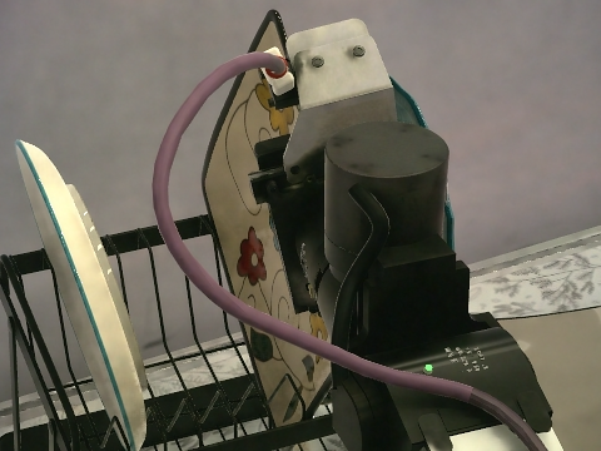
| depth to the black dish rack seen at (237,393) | 1.38 m |
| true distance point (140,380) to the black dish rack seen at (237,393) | 0.31 m |
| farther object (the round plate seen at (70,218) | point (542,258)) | Point (542,258) |
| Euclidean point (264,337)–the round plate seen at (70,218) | 0.21 m |
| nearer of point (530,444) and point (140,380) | Point (530,444) |
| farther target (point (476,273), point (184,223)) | Point (476,273) |
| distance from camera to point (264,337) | 1.18 m |
